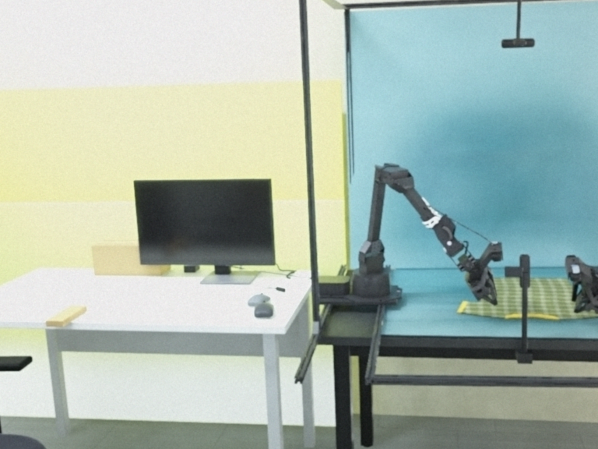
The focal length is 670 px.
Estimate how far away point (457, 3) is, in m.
2.420
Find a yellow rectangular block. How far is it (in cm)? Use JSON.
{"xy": [71, 314], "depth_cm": 213.3}
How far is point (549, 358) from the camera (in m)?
1.931
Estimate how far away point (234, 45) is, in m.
2.763
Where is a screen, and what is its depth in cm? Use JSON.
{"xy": [230, 233], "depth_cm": 251.7}
